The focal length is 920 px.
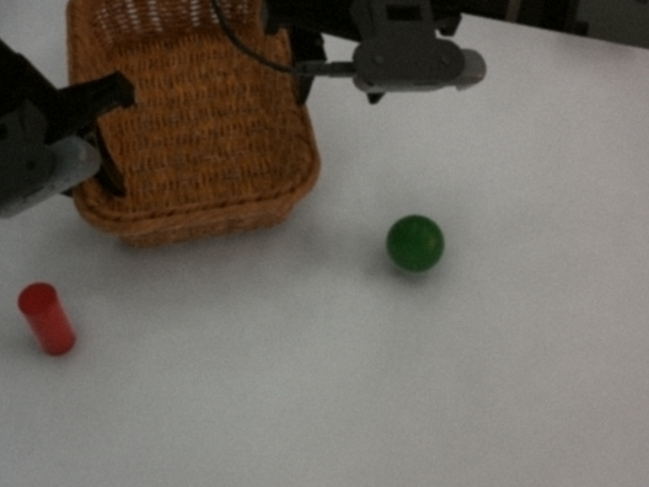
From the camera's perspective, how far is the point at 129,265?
72.2 cm

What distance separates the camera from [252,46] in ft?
2.79

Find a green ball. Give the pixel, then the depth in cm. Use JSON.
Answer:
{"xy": [417, 240], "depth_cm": 67.9}

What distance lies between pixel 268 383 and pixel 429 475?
0.13 metres

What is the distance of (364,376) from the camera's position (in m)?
0.66

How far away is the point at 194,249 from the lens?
73.0cm

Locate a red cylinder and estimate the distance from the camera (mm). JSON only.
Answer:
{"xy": [53, 330], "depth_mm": 647}

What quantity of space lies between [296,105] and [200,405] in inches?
9.24

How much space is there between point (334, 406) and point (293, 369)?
42 mm

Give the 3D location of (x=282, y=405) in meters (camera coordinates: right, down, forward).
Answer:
(-0.030, 0.114, 0.650)

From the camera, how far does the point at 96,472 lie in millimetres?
623

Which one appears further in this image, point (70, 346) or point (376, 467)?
point (70, 346)

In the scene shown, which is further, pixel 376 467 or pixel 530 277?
pixel 530 277

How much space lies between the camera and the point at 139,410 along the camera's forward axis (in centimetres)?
64.9

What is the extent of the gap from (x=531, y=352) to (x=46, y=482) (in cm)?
35.1

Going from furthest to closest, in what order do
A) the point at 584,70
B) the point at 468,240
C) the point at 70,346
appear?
the point at 584,70 > the point at 468,240 > the point at 70,346

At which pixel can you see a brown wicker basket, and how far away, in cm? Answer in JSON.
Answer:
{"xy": [229, 217], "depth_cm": 66.8}

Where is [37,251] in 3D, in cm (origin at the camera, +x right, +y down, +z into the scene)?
(-22.8, 0.6, 73.1)

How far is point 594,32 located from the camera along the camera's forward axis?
192.0 centimetres

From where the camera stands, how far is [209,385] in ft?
2.16
